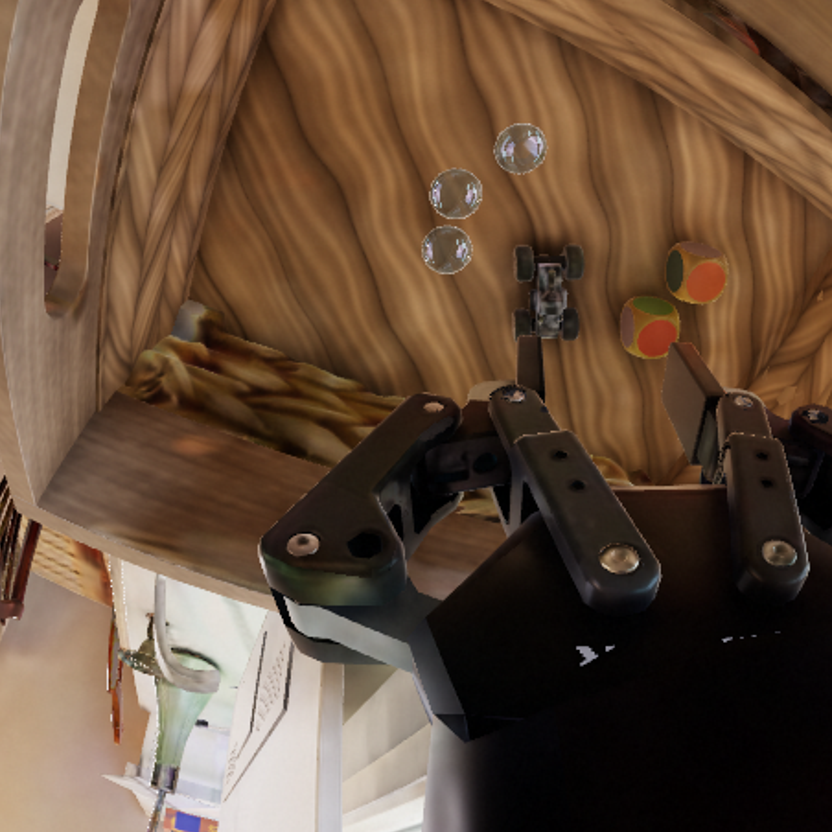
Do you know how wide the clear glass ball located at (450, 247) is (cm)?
1.7
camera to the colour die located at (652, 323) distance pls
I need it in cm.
19.8
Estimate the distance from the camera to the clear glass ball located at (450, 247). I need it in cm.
18.6
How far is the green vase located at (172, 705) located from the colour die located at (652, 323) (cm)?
97.7
